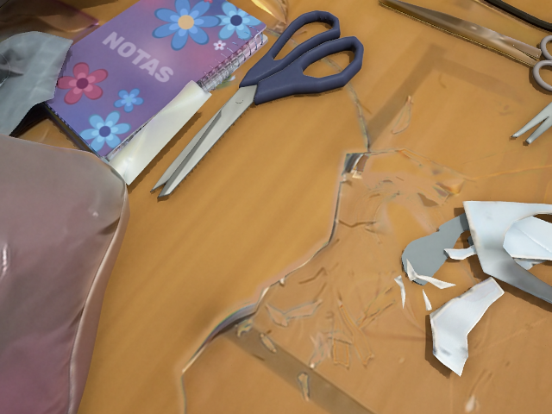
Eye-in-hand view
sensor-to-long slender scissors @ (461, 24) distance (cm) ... 43.8
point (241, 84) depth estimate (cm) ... 42.0
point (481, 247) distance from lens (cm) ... 32.6
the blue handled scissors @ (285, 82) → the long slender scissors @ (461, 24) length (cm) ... 18.4
